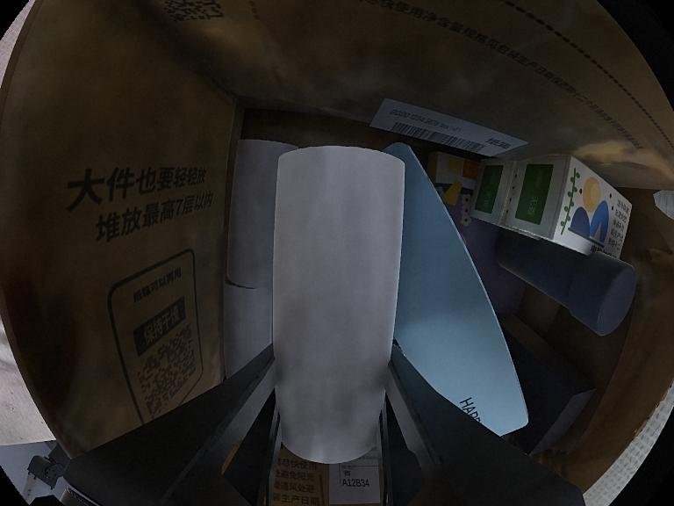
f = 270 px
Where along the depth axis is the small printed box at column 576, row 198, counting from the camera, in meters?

About 0.104 m

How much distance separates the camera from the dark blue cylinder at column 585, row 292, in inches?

About 4.1 in

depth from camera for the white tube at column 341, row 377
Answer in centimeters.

About 6.8 cm

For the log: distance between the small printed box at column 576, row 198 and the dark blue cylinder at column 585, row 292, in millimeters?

About 51 mm

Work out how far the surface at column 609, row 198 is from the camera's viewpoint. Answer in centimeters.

About 10.4 cm

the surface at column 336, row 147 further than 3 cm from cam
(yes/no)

Yes

